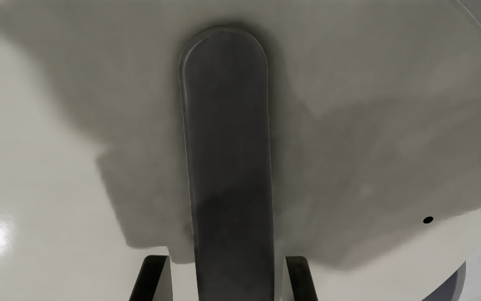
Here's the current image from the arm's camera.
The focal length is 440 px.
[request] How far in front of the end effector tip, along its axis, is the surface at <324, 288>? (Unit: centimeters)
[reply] 2.7 cm
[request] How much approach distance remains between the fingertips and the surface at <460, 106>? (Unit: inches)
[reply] 0.3 in
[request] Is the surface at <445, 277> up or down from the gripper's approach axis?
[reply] Down
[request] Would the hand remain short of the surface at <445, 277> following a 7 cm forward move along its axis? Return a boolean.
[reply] False
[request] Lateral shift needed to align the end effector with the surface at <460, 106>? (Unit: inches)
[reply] Right by 2.7 in
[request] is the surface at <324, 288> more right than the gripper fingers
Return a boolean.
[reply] True
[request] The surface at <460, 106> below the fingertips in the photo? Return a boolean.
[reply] False
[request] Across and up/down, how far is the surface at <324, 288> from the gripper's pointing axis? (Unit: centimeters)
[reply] Right by 3.8 cm / down by 2.8 cm
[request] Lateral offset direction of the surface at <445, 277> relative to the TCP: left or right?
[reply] Right
